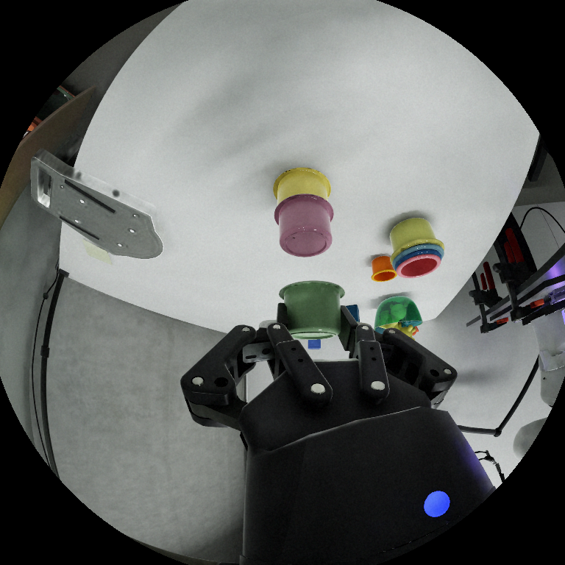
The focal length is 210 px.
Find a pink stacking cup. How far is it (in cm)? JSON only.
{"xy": [296, 221], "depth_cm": 16.6}
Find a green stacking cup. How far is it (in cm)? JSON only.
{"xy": [310, 296], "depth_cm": 14.5}
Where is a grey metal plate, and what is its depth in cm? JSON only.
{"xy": [106, 217], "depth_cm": 21.2}
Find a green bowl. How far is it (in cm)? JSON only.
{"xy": [404, 305], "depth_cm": 48.0}
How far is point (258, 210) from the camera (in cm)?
25.1
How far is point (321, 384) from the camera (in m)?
0.07
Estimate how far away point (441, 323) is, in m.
0.82
